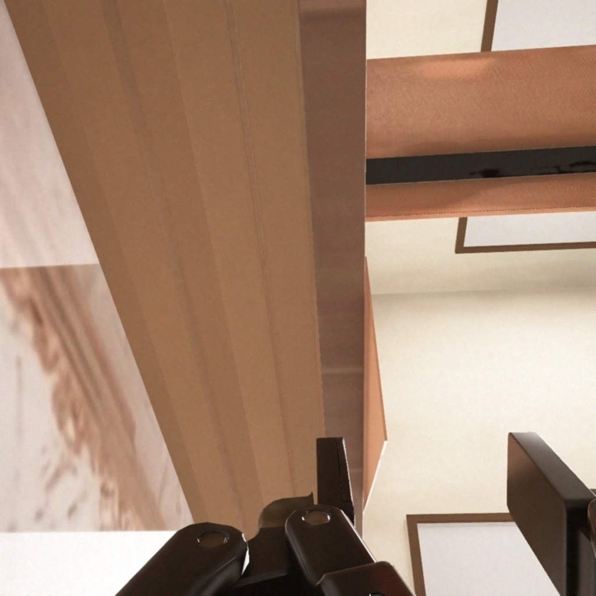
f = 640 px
Query: Going by depth from the camera, is point <319, 442> the nearer one relative to point <424, 128>? Reply YES or NO.
Result: YES
Query: What's the z-distance of point <412, 125> from the camera? Measure in meters. Just the number.
Result: 0.735
Query: How far into the scene is point <433, 90>, counting from the camera? Measure in meters. Just the number.
Result: 0.724
